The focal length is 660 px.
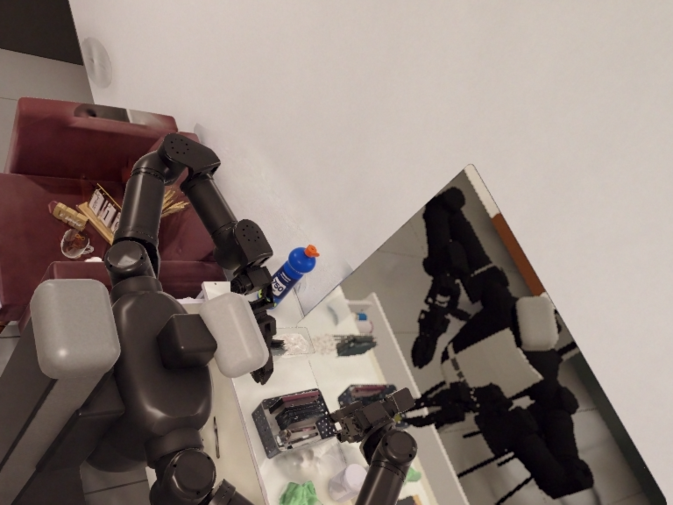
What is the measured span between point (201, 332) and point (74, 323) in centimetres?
25.6

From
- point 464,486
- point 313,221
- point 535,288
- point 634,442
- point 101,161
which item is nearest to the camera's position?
point 634,442

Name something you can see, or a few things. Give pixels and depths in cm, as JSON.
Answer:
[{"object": "wooden flip calendar", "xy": [106, 228], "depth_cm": 240.4}, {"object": "white canister", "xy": [352, 477], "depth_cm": 165.3}, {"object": "grey perforated basket", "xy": [264, 416], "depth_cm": 164.6}]

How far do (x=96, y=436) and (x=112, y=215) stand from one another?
1297 millimetres

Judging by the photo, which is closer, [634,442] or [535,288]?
[634,442]

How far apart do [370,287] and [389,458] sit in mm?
542

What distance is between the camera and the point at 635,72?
1230 mm

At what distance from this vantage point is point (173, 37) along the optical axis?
2.75 meters

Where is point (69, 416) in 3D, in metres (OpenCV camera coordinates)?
(-0.460, 0.283, 1.129)

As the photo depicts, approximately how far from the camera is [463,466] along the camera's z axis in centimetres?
148.8

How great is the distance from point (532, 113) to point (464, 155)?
19.4 centimetres

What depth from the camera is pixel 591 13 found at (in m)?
1.30

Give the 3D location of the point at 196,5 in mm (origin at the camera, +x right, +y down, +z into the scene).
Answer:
(-554, -977, 2597)

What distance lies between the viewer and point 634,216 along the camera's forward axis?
4.020ft

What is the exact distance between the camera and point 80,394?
1.07 m

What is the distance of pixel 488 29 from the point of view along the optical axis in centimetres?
149.6

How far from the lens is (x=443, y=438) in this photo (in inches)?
60.34

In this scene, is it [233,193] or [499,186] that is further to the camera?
[233,193]
